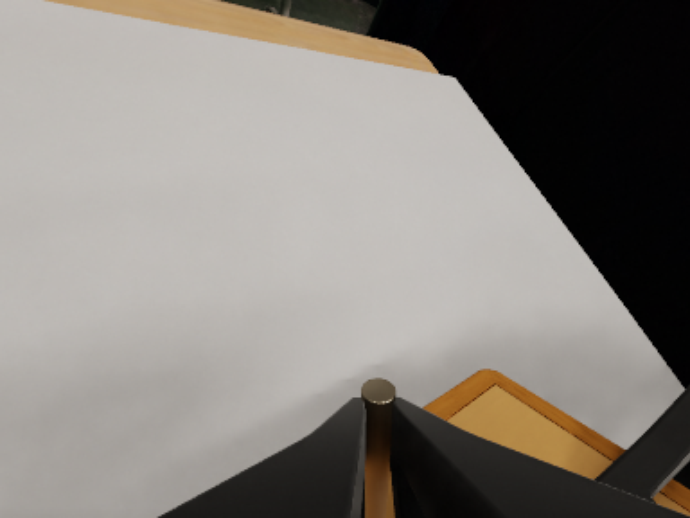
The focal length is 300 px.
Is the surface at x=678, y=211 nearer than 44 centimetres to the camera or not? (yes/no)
no
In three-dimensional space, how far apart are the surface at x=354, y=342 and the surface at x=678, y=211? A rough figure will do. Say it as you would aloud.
one hundred thirty-six centimetres
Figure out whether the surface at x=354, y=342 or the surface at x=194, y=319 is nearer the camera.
the surface at x=194, y=319
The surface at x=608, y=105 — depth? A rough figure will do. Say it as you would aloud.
one hundred three centimetres
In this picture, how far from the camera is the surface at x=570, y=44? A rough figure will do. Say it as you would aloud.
one hundred fourteen centimetres
